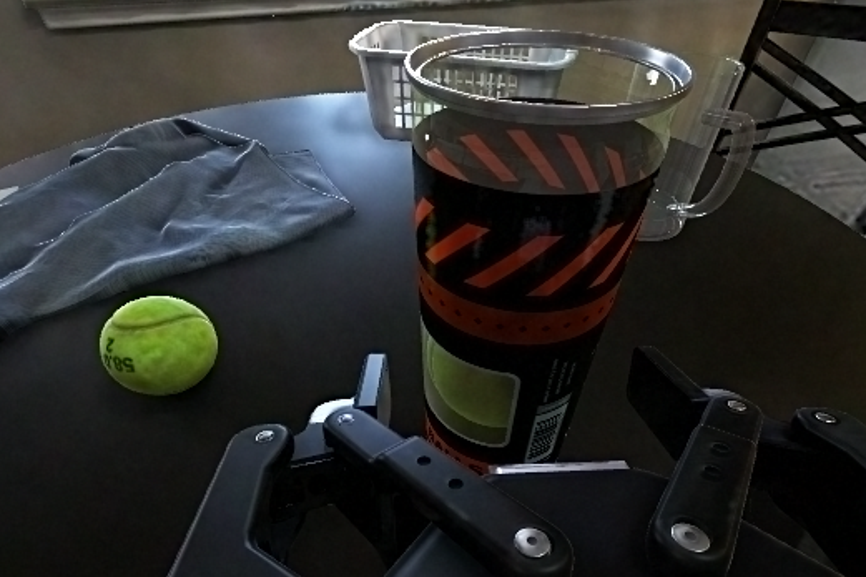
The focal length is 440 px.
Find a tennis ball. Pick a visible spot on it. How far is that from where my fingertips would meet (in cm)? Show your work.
Where the fingertips would meet: at (506, 358), depth ≈ 16.9 cm
Tennis ball: at (173, 330), depth ≈ 27.6 cm
Ahead = object depth − fingertip depth = 27.6 − 16.9 = 10.7 cm
Right of the fingertips ≈ -19.2 cm
Down from the fingertips ≈ -1.4 cm
Total distance = √(ahead² + right² + down²) = √(10.7² + (-19.2)² + (-1.4)²) = 22.0 cm
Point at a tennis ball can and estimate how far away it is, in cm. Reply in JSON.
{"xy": [504, 135], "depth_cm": 10.1}
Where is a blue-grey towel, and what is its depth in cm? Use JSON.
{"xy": [253, 207], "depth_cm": 47.1}
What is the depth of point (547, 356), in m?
0.149
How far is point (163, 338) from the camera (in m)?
0.271
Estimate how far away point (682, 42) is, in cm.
131.2
